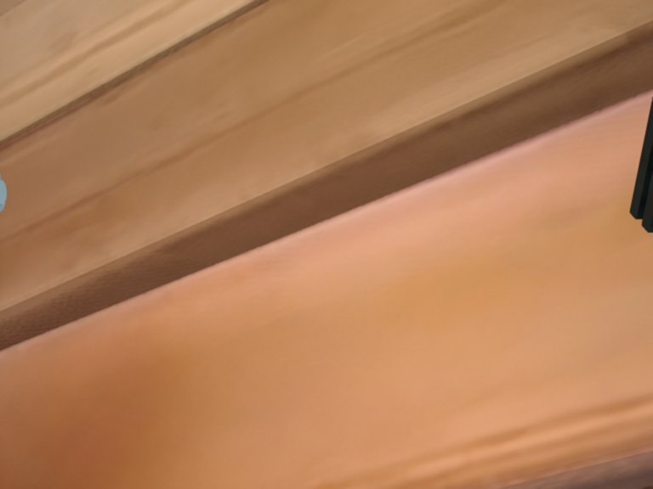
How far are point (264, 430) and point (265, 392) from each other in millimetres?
12

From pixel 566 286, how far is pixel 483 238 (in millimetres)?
30

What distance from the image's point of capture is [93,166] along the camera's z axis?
342mm

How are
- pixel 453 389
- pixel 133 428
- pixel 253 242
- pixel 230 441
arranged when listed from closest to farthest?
pixel 453 389
pixel 230 441
pixel 133 428
pixel 253 242

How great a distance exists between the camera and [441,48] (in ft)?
0.90

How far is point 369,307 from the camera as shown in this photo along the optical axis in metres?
0.24

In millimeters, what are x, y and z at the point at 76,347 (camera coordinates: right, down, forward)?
(-97, 40, 298)

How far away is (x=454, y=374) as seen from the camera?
0.22 metres

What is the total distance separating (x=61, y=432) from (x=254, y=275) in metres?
0.09

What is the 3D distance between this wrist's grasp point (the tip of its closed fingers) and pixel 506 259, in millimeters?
130

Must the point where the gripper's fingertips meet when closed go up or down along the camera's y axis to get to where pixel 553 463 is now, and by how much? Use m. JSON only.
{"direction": "down", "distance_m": 0.077}

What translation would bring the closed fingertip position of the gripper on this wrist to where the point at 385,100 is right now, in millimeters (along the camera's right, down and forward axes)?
(22, -32, 165)

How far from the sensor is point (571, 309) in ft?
0.69

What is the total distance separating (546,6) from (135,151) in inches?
7.02

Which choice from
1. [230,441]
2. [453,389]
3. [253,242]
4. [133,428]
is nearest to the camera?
[453,389]

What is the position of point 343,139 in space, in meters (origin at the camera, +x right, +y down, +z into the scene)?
(0.006, -0.038, 0.278)

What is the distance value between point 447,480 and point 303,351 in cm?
6.4

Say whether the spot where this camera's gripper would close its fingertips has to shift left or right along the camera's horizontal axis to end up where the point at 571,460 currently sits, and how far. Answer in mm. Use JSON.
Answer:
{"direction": "right", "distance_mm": 63}

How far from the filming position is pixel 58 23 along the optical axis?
410 millimetres

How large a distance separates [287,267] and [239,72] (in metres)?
0.10

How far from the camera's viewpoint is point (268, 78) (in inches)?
12.25

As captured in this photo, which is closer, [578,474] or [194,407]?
[578,474]

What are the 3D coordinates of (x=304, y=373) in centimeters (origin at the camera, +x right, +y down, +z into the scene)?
(-0.7, 4.1, 24.4)

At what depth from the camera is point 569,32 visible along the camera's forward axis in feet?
0.82

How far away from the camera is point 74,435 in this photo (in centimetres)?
27.9

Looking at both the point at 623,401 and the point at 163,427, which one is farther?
the point at 163,427

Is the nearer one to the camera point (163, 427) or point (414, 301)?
point (414, 301)
